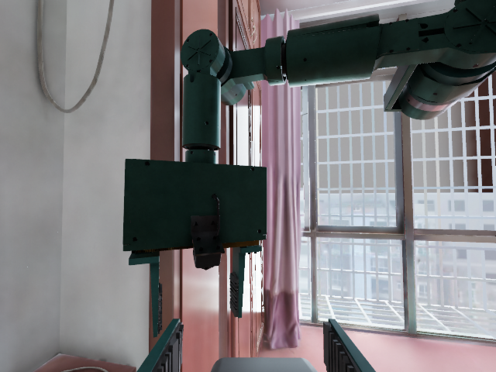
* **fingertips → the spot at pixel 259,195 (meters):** 0.15
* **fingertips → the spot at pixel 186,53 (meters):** 0.29
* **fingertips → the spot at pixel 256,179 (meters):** 0.16
